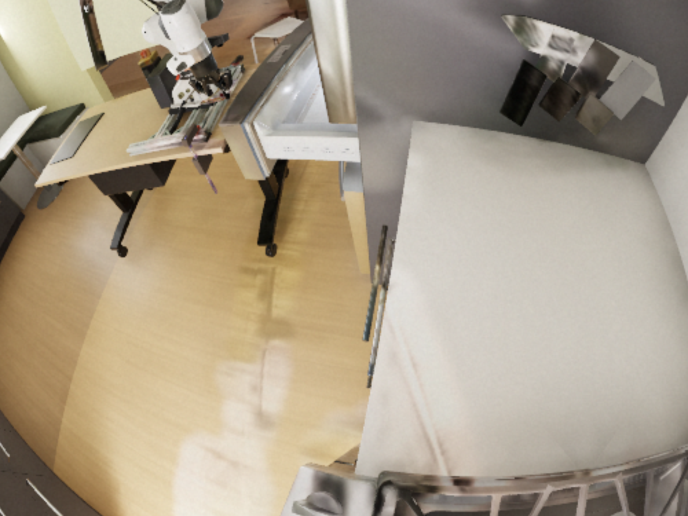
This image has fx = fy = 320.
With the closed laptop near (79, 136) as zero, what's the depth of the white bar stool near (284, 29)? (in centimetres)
88.2
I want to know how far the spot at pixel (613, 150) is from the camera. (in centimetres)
54.1
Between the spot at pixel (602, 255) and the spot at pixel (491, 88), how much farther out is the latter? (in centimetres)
8.5
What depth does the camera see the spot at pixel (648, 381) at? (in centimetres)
32.2
